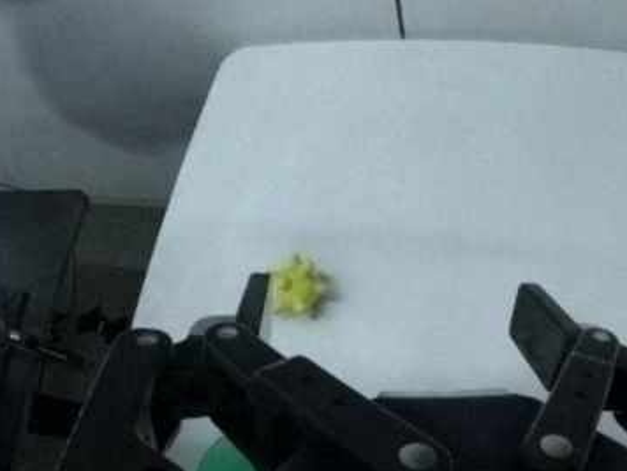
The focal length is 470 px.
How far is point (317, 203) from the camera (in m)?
0.601
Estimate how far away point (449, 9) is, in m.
0.636
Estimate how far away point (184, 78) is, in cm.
89.1
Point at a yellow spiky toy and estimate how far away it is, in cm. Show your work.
Pixel: (300, 286)
Endpoints: (281, 269), (311, 316)
Size in pixels = √((311 - 281)² + (316 - 269)²) = 56 px
Real size ≈ 6.4 cm
Depth = focal length · real size / size in pixels = 470 · 6.4 / 56 = 53.7 cm
